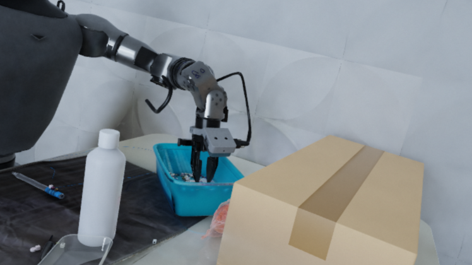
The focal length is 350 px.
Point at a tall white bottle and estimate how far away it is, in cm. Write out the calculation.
Location: (104, 217)
Endpoints: (95, 235), (107, 148)
Size in the image = √((107 − 95)² + (235 − 148)²) = 88 px
Actual size ≈ 12.3 cm
Depth = focal length × actual size / size in the image = 350 × 12.3 / 88 = 48.9 cm
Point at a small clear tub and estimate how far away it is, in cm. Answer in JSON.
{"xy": [64, 255], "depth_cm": 46.5}
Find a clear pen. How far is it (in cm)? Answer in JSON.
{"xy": [56, 192], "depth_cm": 59.5}
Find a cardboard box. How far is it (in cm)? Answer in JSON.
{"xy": [289, 221], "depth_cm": 43.2}
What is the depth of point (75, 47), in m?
0.71
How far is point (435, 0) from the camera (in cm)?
82.3
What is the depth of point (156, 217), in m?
0.61
